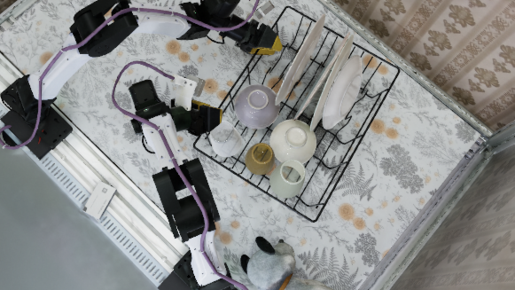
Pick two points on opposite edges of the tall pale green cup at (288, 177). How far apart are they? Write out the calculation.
True size ~ 7.7 cm
Edges: (277, 166), (300, 190)
Apparent size = sqrt((300 - 277)**2 + (190 - 166)**2) = 33 px
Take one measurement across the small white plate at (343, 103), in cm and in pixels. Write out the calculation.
True size ~ 19.5 cm
Edges: (325, 129), (360, 58)
Apparent size = sqrt((360 - 325)**2 + (129 - 58)**2) = 79 px
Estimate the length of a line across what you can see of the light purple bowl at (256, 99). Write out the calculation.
True size ~ 11.5 cm
Edges: (234, 106), (280, 106)
Apparent size = 280 - 234 = 46 px
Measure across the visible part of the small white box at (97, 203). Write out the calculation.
True size ~ 8.2 cm
Edges: (91, 215), (108, 184)
Apparent size = sqrt((108 - 91)**2 + (215 - 184)**2) = 35 px
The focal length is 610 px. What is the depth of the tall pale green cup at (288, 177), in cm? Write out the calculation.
Depth = focal length * true size / apparent size = 610 * 7.7 / 33 = 142.3 cm
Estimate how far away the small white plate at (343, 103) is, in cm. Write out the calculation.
Depth = focal length * true size / apparent size = 610 * 19.5 / 79 = 150.6 cm
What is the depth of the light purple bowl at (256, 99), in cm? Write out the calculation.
Depth = focal length * true size / apparent size = 610 * 11.5 / 46 = 152.5 cm
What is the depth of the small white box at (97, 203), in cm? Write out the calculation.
Depth = focal length * true size / apparent size = 610 * 8.2 / 35 = 142.9 cm
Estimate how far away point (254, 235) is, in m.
1.469
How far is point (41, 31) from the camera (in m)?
1.634
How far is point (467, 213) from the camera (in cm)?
140.5
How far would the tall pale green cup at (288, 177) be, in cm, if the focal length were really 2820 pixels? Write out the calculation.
Depth = focal length * true size / apparent size = 2820 * 7.7 / 33 = 658.0 cm
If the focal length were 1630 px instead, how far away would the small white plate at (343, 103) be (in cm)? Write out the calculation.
Depth = focal length * true size / apparent size = 1630 * 19.5 / 79 = 402.3 cm
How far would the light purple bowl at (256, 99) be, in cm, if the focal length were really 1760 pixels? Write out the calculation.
Depth = focal length * true size / apparent size = 1760 * 11.5 / 46 = 440.0 cm
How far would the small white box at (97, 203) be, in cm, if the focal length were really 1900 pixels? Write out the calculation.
Depth = focal length * true size / apparent size = 1900 * 8.2 / 35 = 445.1 cm
